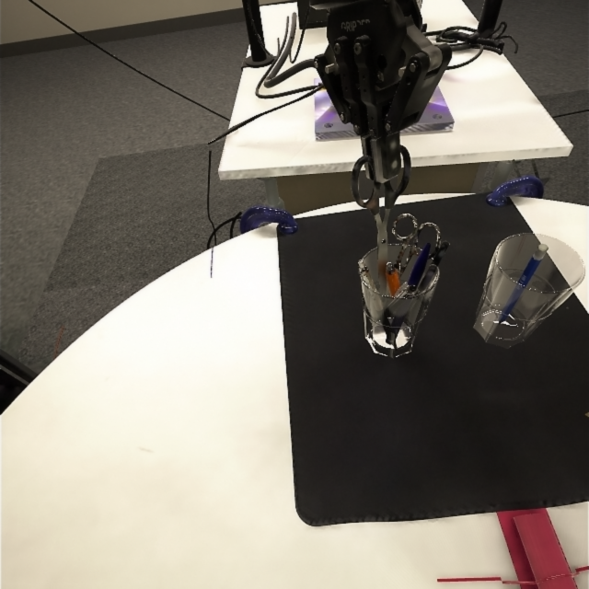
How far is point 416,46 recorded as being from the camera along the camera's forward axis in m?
0.224

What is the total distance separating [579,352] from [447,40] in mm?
814

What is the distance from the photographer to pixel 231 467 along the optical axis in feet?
1.293

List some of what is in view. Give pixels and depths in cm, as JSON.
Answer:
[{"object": "clear glass", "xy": [497, 309], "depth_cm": 39.2}, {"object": "blue curved tube", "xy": [513, 186], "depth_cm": 56.9}, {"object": "black scissors", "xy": [383, 224], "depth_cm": 34.8}, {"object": "blue writing utensil", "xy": [539, 257], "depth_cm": 30.4}, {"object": "pink cylinder", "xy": [542, 571], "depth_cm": 29.7}]

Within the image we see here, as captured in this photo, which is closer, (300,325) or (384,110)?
(384,110)

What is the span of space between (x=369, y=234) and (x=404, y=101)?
1.102ft

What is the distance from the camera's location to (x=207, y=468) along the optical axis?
39.5cm

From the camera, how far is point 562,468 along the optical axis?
0.358 metres

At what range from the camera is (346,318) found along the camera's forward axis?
487 millimetres

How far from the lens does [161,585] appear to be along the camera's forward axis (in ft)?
1.112

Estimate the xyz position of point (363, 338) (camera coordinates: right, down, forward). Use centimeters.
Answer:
(8.6, 5.4, 46.6)

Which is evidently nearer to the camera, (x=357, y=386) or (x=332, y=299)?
(x=357, y=386)

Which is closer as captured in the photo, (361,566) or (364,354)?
(361,566)

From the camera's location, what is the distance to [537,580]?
29.8 cm

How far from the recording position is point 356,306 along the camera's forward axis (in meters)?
0.497

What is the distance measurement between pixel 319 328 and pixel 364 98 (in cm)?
28.3

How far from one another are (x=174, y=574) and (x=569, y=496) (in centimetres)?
36.9

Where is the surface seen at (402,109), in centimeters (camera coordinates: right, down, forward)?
(7.2, -12.3, 24.8)
